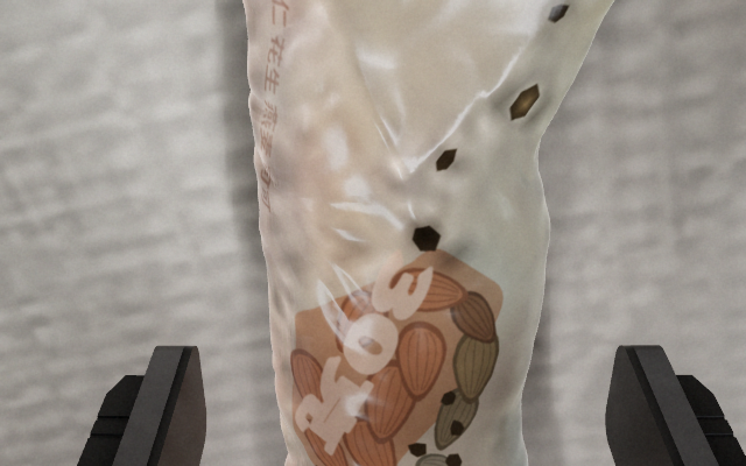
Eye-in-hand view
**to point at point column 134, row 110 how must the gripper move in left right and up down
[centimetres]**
5.3 to the left and 3.9 up

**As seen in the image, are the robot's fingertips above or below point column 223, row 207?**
below

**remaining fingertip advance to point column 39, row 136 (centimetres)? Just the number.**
3.3

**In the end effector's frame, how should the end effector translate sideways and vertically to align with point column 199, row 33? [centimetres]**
3.8 to the left and 5.5 up

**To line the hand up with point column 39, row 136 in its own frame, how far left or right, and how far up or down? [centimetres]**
7.2 to the left and 3.4 up

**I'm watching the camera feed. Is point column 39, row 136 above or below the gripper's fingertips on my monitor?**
above

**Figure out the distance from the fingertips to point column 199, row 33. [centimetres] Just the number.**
7.4

